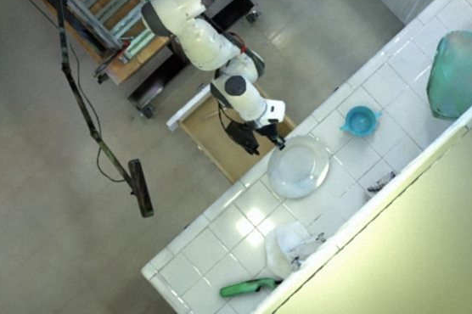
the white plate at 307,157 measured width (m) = 0.21
